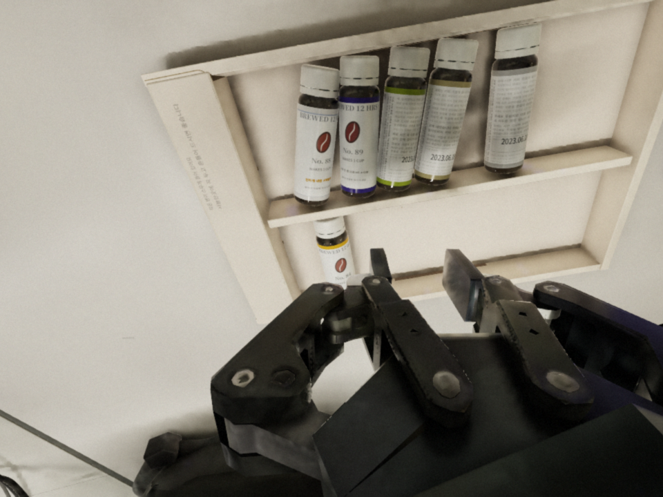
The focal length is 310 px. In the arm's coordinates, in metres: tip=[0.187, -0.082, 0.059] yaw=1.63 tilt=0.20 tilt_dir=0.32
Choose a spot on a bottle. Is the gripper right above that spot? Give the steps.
Bottle: at (402, 134)
Where the gripper would land: (388, 206)
Gap right in the image ~ 0.000 m
Gap up in the image ~ 0.057 m
Image right, in the arm's axes = (cos(yaw), sin(yaw)) = (cos(1.63), sin(1.63)) = (-0.059, 0.998)
Image up, in the arm's axes = (-sin(yaw), cos(yaw)) = (-0.998, -0.059)
Move = gap right * image right + gap up * image up = 0.000 * (-0.059, 0.998) + 0.057 * (-0.998, -0.059) = (-0.057, -0.003) m
New position = tip + move = (0.187, -0.082) + (-0.057, -0.003) = (0.130, -0.085) m
Length of the move = sqrt((-0.057)**2 + (-0.003)**2) = 0.057 m
Lined up (within 0.02 m)? 0.057 >= 0.02, so no
